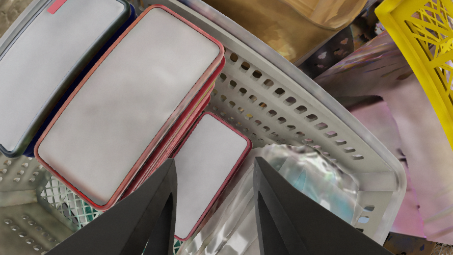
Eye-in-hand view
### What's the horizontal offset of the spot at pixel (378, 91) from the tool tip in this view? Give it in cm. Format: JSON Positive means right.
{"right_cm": 17.1}

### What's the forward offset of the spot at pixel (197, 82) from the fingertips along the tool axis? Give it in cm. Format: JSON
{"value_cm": 10.4}

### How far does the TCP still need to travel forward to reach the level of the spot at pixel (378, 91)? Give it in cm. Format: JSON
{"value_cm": 13.9}

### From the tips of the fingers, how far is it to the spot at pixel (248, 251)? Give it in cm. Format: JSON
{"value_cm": 16.1}

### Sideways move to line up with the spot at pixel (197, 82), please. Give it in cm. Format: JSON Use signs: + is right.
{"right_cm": -1.2}

